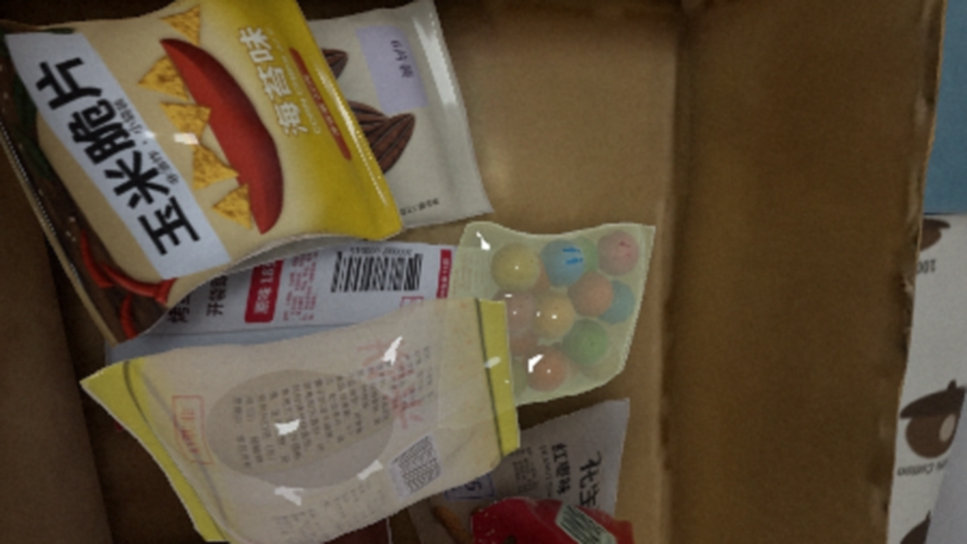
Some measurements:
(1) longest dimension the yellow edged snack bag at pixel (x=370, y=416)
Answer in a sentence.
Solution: End to end, the yellow edged snack bag at pixel (x=370, y=416) spans about 4.9 inches.
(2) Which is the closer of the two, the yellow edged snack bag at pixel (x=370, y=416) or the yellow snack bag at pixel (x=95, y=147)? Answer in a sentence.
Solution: Looking at the yellow edged snack bag at pixel (x=370, y=416) and the yellow snack bag at pixel (x=95, y=147), what sits nearer the lens is the yellow snack bag.
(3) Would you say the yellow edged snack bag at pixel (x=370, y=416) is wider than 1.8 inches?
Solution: yes
